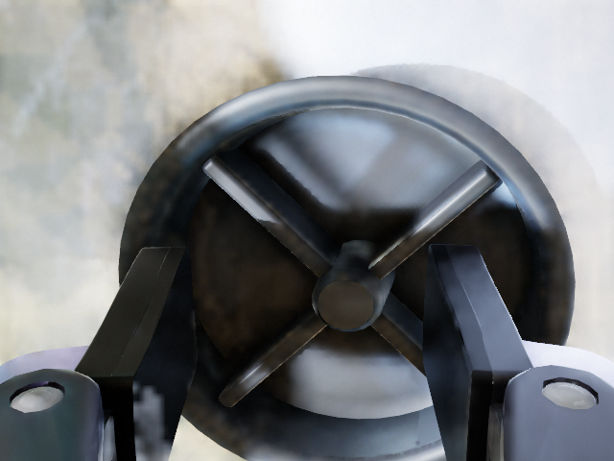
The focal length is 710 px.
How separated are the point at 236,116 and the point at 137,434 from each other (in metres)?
0.06

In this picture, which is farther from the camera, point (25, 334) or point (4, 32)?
point (25, 334)

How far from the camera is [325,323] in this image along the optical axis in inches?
5.08

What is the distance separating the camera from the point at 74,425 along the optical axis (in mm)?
65

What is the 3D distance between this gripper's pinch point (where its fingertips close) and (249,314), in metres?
0.03

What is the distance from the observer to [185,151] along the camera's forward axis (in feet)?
0.39

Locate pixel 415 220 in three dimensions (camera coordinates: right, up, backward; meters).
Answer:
(0.020, 0.002, -0.131)

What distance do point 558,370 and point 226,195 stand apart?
79mm

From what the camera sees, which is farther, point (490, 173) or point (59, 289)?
point (59, 289)

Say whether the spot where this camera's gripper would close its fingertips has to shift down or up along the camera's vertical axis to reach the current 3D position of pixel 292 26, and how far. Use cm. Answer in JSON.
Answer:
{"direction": "up", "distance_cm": 5.0}

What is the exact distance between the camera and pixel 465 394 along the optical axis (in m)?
0.08

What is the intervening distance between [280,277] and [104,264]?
3.9 cm

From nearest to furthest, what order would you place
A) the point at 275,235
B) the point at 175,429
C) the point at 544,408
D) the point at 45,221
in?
the point at 544,408 < the point at 175,429 < the point at 275,235 < the point at 45,221

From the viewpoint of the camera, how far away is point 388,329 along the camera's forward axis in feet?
0.43

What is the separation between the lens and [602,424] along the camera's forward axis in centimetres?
6.4

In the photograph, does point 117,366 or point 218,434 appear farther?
point 218,434

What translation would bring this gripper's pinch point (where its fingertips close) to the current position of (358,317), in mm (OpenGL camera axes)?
(9, -4, -11)

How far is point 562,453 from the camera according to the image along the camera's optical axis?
61 millimetres

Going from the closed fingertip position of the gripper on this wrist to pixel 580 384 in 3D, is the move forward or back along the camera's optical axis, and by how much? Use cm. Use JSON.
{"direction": "back", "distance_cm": 4.5}

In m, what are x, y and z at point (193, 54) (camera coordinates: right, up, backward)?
(-0.022, 0.034, -0.137)

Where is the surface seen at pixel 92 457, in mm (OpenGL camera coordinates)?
(-19, -20, -61)

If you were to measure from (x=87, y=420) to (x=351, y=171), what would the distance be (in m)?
0.08

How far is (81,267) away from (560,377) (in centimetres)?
10.9

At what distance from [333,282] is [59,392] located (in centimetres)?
6.2

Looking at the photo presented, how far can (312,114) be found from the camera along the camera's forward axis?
0.424 feet

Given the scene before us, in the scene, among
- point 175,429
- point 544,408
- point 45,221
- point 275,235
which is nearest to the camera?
point 544,408

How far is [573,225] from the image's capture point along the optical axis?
5.84 inches
